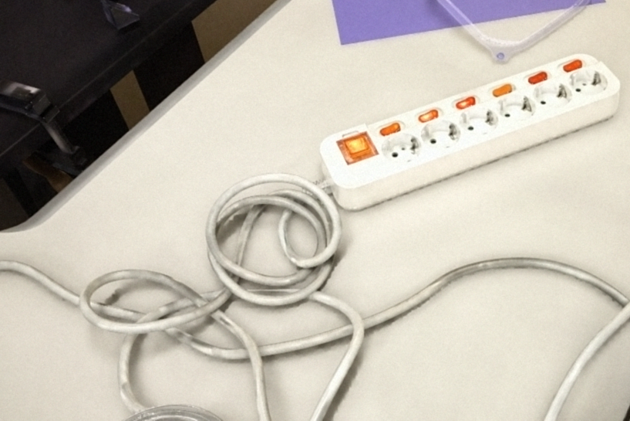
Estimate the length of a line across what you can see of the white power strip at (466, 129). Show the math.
Physical size: about 8.0 cm
Opposite edges: (454, 95), (479, 165)
Size in the image = sqrt((479 - 454)^2 + (165 - 95)^2) = 74 px
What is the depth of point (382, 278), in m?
0.707
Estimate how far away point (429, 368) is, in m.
0.644
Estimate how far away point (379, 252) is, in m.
0.727
